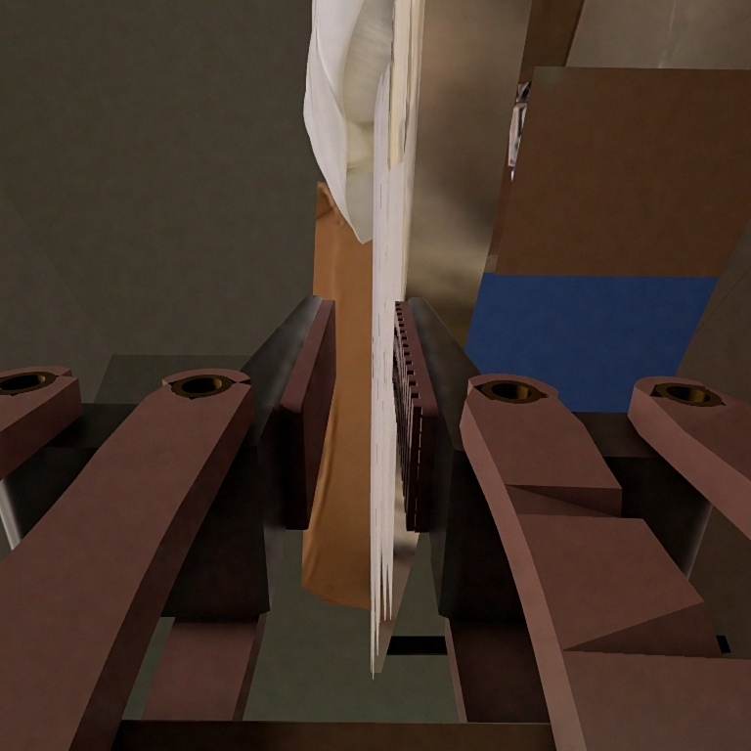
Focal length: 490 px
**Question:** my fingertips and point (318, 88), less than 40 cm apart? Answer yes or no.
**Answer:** yes

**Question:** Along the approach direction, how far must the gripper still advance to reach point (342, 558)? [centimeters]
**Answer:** Point (342, 558) is 19.1 cm ahead.

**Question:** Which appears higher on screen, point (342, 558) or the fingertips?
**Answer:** In the frame, the fingertips appear higher than point (342, 558).

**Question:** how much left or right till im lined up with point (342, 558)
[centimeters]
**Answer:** I'd say 2.2 cm to the left.

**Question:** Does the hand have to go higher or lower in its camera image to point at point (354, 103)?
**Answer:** I'd say up.

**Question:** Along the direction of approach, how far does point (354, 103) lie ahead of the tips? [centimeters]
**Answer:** Roughly 21.7 cm.

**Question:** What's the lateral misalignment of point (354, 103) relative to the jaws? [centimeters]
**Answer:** From here, 0.9 cm to the left.

